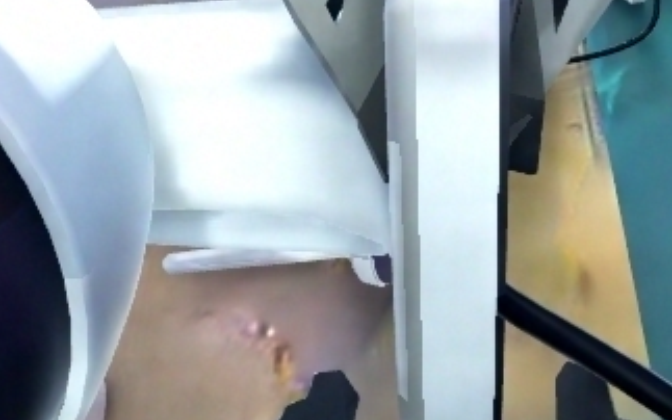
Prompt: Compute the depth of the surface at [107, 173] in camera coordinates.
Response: About 12.2 cm.

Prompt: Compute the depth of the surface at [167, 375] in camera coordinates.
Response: About 46.3 cm.

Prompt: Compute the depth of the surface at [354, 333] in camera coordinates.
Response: About 43.1 cm.

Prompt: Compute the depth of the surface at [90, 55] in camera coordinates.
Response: About 13.1 cm.

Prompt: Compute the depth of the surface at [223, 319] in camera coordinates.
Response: About 46.9 cm.

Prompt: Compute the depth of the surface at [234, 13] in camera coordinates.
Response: About 15.1 cm.

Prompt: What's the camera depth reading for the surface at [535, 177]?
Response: It's roughly 43.9 cm from the lens.

